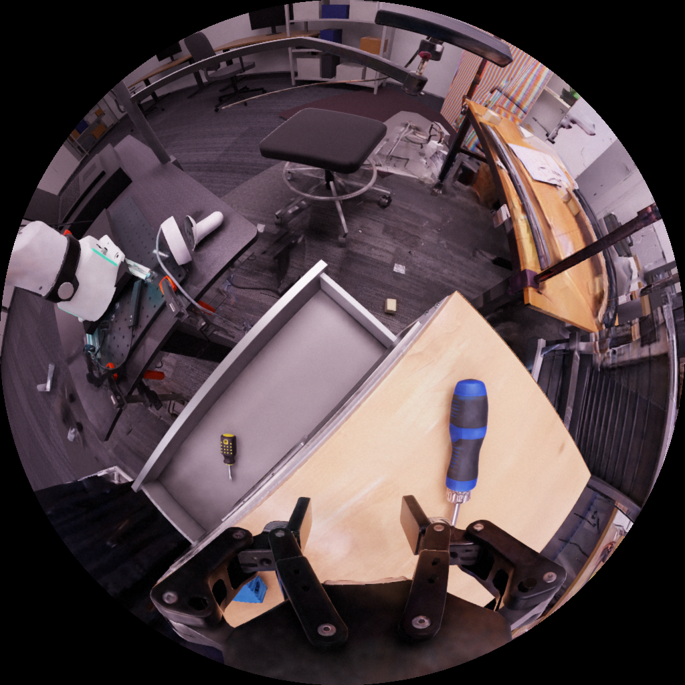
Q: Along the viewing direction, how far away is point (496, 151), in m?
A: 0.506 meters.
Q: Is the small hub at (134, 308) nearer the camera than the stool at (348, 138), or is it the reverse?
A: The small hub.
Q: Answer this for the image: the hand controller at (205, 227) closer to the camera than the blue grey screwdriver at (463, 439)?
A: No.
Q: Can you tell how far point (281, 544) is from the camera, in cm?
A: 7.1 centimeters.
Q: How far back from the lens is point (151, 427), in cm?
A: 100.6 centimeters.
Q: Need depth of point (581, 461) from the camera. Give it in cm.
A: 21.4 centimeters.
